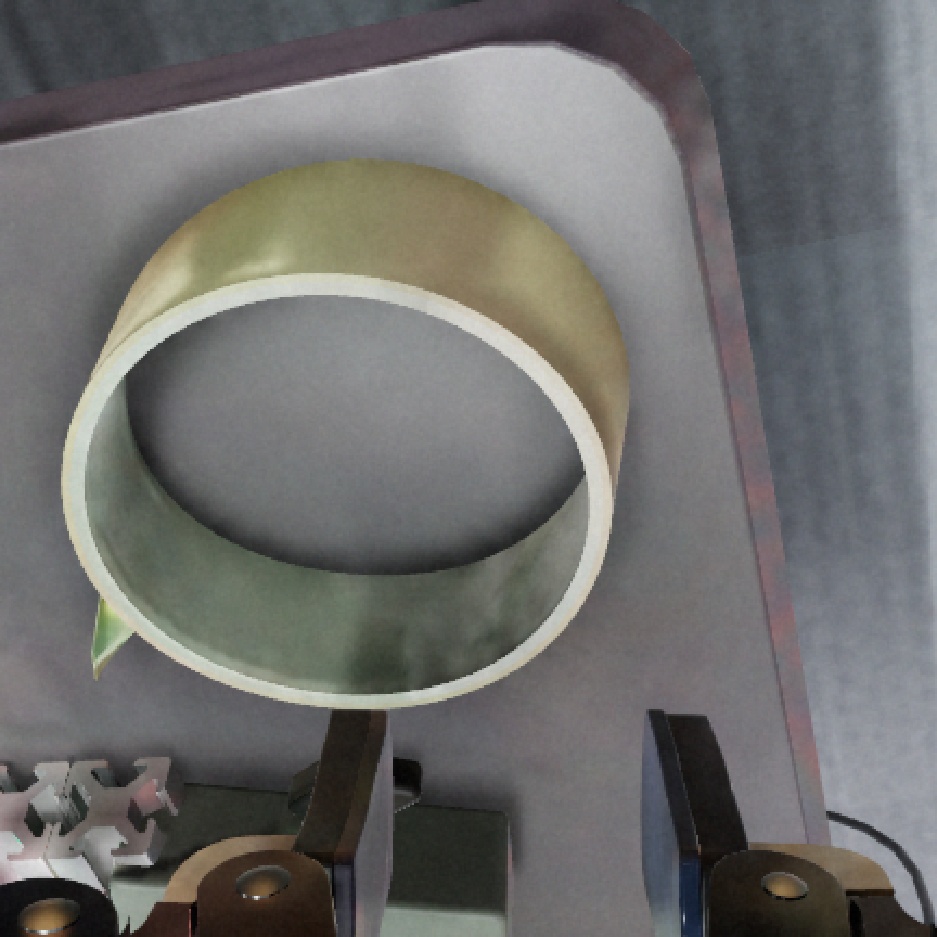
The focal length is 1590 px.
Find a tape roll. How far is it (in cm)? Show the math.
Position in the image: (411, 226)
Endpoints: (80, 398), (620, 467)
Span in pixels = √((620 − 80)² + (467 − 398)²) = 544 px
Physical span ≈ 7.7 cm
Distance = focal length × physical span / span in pixels = 1590 × 7.7 / 544 = 22.5 cm
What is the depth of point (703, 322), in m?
0.242
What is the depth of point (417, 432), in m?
0.256
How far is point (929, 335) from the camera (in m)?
1.237
